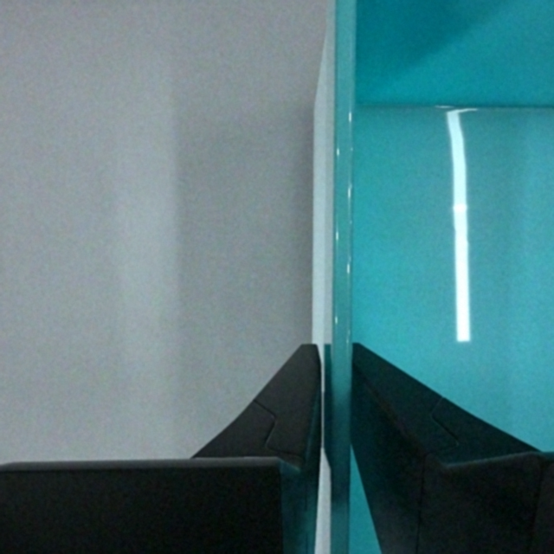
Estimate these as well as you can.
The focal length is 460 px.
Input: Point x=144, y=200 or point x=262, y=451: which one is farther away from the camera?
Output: point x=144, y=200
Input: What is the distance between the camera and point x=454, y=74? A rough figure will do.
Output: 15 cm
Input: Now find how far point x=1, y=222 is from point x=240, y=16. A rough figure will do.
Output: 12 cm
